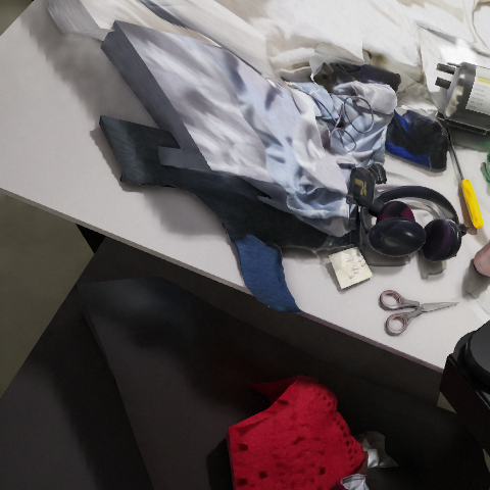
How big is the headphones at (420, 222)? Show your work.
True span: about 19.8 cm
Edges: (359, 215), (469, 229)
Span in the image = sqrt((469 - 359)^2 + (229 - 215)^2) = 111 px
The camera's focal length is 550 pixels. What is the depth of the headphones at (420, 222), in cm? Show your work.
Depth = focal length * true span / span in the image = 550 * 19.8 / 111 = 98.1 cm
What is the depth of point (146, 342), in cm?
106.5
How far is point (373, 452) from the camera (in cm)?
107.2
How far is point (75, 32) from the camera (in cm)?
109.4
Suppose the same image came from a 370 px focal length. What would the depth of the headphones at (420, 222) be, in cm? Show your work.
Depth = focal length * true span / span in the image = 370 * 19.8 / 111 = 66.0 cm
